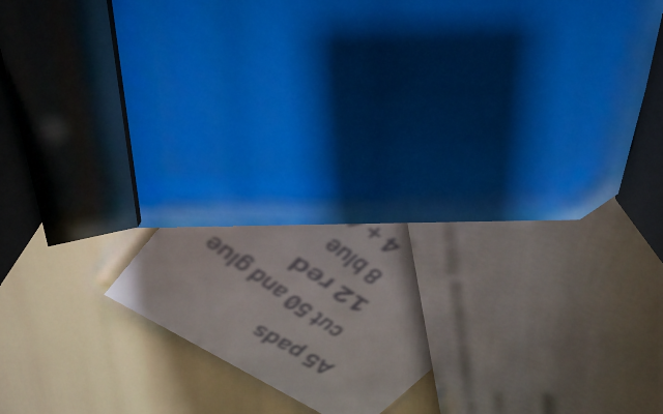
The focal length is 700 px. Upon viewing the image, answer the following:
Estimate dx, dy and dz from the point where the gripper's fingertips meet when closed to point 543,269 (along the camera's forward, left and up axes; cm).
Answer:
(10.3, -6.0, -3.0)

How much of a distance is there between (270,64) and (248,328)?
0.503 feet

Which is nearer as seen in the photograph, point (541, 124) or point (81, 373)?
point (541, 124)

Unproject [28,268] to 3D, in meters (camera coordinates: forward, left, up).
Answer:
(0.224, 0.098, -0.020)

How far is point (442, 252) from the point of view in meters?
0.21

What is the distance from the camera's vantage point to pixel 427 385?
9.76 inches

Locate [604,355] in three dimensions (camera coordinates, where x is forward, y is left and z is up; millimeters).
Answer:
(199, -78, -43)

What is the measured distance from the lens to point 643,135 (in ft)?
0.30

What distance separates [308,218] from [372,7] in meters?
0.03

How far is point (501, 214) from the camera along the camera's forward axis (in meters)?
0.10

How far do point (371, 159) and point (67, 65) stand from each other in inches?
1.61

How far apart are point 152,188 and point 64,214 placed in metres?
0.01

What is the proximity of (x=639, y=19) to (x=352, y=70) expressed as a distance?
0.118 ft

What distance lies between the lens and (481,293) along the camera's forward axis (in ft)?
0.69

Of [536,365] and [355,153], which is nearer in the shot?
[355,153]

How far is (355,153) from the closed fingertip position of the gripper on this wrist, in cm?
0.6

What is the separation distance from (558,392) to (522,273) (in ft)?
0.14

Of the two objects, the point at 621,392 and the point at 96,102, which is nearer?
the point at 96,102

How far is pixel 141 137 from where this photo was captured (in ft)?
0.31

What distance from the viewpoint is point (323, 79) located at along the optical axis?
0.09 metres

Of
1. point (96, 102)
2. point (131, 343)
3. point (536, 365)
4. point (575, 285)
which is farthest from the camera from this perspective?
point (131, 343)

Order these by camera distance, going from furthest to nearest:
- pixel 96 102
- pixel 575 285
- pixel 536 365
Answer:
1. pixel 536 365
2. pixel 575 285
3. pixel 96 102

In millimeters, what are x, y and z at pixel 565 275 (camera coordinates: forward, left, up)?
(195, -65, -19)

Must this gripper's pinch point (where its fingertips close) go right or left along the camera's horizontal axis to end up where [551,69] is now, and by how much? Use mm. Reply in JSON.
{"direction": "right", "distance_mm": 28}

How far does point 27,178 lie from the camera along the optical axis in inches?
3.71

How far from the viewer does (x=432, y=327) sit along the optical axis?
0.737 ft
